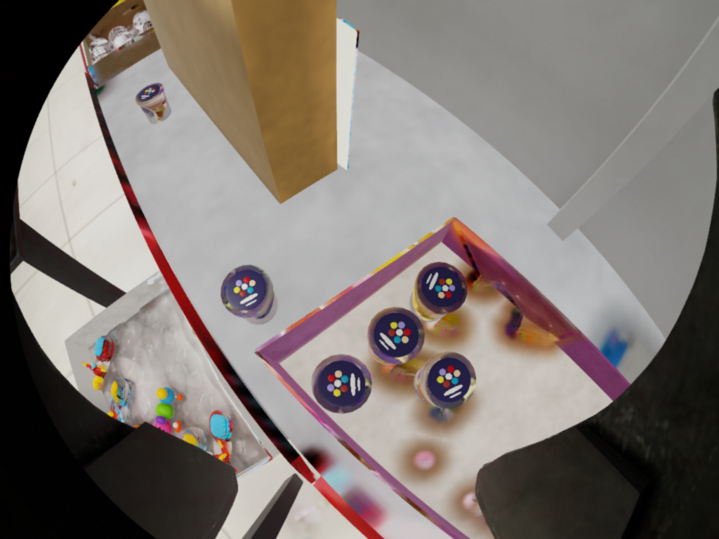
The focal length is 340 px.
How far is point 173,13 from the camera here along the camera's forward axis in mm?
256

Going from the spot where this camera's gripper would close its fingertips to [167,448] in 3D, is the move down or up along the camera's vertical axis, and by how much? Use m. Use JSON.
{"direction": "up", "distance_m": 0.023}

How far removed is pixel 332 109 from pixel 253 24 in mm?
134

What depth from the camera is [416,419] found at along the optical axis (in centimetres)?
29.0

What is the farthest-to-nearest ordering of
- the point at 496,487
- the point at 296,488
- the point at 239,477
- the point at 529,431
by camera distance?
the point at 296,488 → the point at 239,477 → the point at 529,431 → the point at 496,487

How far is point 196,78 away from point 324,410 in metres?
0.413

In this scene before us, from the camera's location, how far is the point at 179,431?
1.421 ft

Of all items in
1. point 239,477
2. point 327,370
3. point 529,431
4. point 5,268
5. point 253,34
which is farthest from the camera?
point 239,477

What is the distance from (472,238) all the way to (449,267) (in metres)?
0.046

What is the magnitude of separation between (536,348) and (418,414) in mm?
146

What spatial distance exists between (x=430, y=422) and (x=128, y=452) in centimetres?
28.9

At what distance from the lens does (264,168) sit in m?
0.331

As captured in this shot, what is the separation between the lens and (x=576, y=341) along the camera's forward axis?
291 mm

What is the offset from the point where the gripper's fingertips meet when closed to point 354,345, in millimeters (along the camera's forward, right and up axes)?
(223, -2, -11)

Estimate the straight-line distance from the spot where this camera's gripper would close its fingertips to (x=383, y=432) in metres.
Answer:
0.214

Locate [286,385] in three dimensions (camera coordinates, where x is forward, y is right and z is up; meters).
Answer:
(0.231, -0.053, -0.084)

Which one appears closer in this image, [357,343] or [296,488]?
[357,343]

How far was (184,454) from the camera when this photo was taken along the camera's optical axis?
0.064 meters

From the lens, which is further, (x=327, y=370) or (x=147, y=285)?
(x=147, y=285)

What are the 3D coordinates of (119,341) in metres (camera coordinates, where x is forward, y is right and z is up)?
(0.490, -0.434, -0.130)

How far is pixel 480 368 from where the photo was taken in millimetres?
310

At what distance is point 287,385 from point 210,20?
0.287 metres

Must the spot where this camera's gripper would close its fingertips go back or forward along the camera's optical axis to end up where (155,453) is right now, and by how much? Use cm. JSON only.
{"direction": "back", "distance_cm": 3.8}

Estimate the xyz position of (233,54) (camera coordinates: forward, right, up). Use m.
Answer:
(0.202, -0.093, 0.160)

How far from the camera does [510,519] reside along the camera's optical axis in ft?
0.207

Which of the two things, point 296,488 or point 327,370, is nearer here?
point 327,370

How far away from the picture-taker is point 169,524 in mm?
51
